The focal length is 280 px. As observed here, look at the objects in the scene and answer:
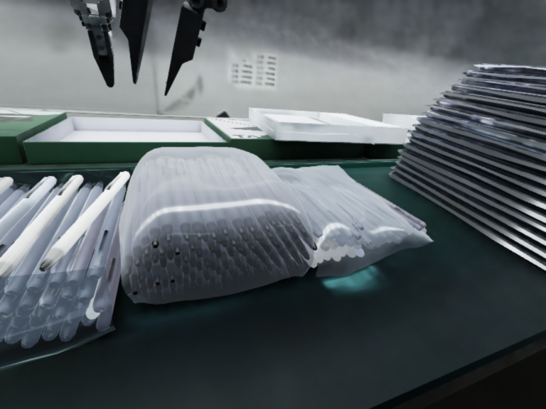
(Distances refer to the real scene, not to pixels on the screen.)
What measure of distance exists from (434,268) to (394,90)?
0.888 m

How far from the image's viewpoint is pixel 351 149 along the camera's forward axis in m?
0.542

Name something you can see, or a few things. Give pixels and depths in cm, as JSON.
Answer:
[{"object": "white tray", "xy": [372, 128], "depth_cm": 49.6}, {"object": "clear bag", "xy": [179, 210], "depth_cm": 17.2}]

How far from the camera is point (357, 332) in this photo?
186 mm

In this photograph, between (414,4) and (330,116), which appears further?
(414,4)

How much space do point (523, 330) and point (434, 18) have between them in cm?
106.3

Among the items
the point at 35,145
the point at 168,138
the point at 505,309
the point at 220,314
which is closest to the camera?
the point at 220,314

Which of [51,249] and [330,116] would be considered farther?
[330,116]

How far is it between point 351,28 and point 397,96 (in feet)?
0.972

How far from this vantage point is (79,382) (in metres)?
0.140

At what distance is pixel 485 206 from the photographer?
0.325 metres

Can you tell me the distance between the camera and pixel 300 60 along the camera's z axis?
31.58 inches

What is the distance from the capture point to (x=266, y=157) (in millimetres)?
482

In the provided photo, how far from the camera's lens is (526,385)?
954mm

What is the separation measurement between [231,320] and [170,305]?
0.141ft

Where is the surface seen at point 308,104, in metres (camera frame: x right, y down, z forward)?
(0.110, -0.315, 0.863)

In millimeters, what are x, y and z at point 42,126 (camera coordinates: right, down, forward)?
(-366, -124, 438)

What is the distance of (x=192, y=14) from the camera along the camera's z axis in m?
0.164
